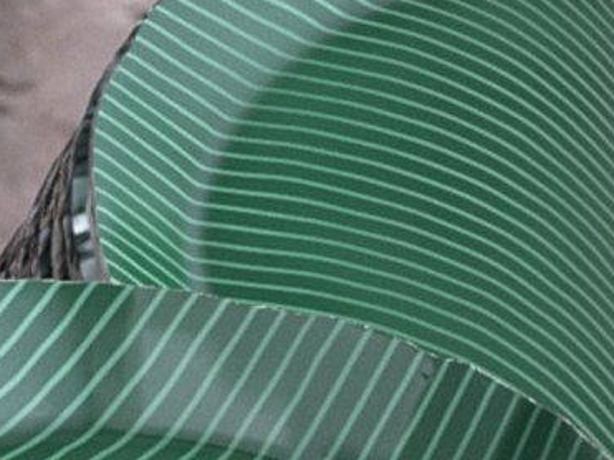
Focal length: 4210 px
[INFO] distance camera to the surface at column 563, row 73: 4 feet
[INFO] farther from viewpoint the surface at column 247, row 70 vs the surface at column 83, row 426: the surface at column 247, row 70
[INFO] distance camera to the surface at column 161, row 414: 4 feet
[INFO] the surface at column 57, row 129 observed depth: 5 feet
[INFO] camera proximity the surface at column 450, row 414 vs the surface at column 239, row 42: the surface at column 450, row 414
[INFO] 3D distance between the surface at column 450, row 414 and the surface at column 239, row 42: 1 foot
